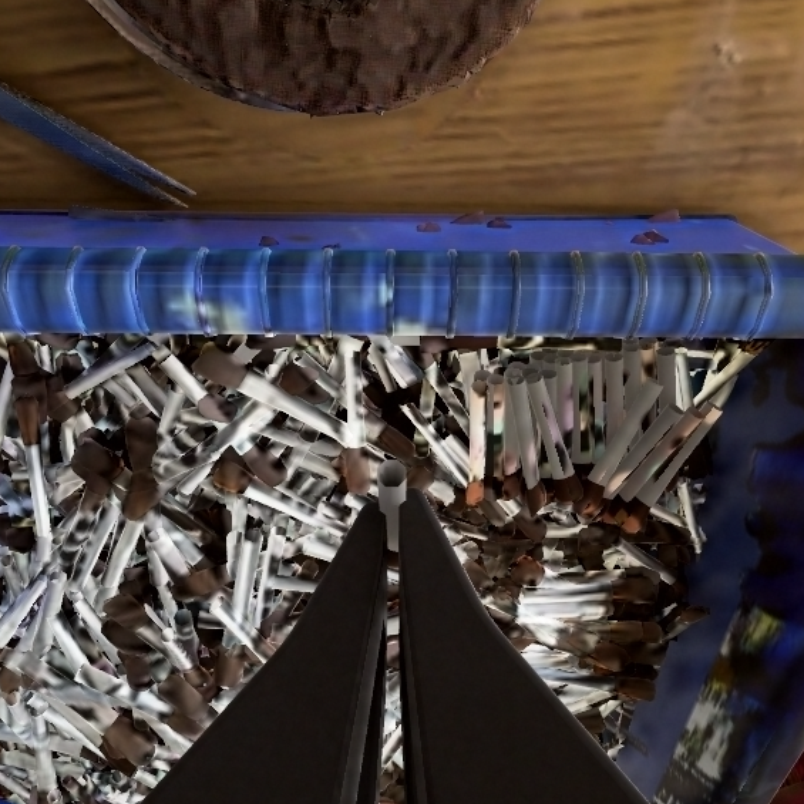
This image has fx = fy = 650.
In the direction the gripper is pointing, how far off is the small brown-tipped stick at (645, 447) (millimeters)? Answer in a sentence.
To be level with the small brown-tipped stick at (645, 447), the gripper must still advance 41 millimeters.
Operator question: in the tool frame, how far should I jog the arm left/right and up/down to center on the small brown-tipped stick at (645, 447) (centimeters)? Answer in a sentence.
It's 5 centimeters to the right and 2 centimeters down in the gripper's frame.
